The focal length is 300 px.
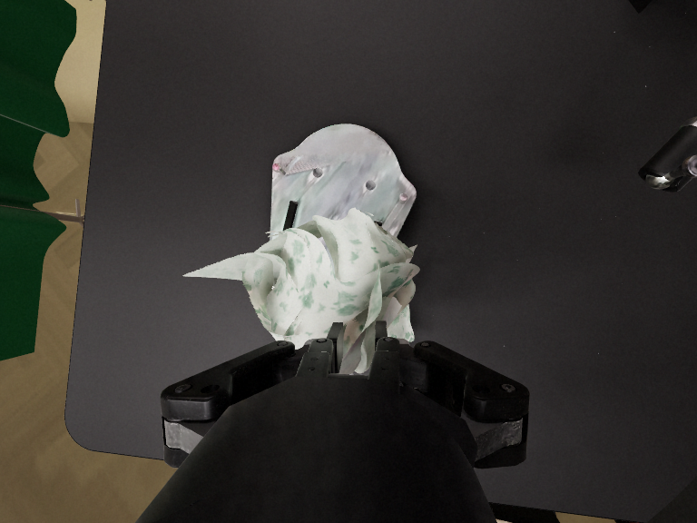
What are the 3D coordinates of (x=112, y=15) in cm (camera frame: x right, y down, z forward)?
(-32.5, -34.5, 45.6)

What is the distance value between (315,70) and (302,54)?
0.091ft

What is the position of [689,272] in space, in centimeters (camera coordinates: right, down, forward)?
(44.2, 1.5, 34.0)

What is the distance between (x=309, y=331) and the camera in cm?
20.4

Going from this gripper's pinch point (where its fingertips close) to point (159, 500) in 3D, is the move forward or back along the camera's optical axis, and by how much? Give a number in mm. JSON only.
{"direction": "back", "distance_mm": 152}

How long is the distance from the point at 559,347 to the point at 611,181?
0.227 m

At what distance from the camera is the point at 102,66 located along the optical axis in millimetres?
458

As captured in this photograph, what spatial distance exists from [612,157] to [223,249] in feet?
1.744

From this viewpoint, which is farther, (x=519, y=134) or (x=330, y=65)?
(x=330, y=65)

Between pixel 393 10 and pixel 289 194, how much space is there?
287 millimetres

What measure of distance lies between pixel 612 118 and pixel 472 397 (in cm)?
46.1

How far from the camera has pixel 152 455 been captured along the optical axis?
443mm

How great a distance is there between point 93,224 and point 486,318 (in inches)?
21.98

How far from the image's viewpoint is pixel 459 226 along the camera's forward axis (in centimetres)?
38.3

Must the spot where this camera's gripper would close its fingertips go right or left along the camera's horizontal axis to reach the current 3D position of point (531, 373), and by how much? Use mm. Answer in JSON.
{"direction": "right", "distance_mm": 233}

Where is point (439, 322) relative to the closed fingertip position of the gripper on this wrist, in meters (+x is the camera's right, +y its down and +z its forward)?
(0.115, 0.032, 0.186)

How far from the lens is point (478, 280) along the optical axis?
1.244ft

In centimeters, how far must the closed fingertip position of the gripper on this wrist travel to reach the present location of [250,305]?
26.4

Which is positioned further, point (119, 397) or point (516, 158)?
point (119, 397)

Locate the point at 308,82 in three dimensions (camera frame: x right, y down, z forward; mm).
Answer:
(-50, -244, 415)

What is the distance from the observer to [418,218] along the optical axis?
1.284 feet

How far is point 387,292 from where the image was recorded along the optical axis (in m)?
0.217

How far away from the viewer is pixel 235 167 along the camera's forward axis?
429mm

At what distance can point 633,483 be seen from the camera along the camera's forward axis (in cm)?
34.8
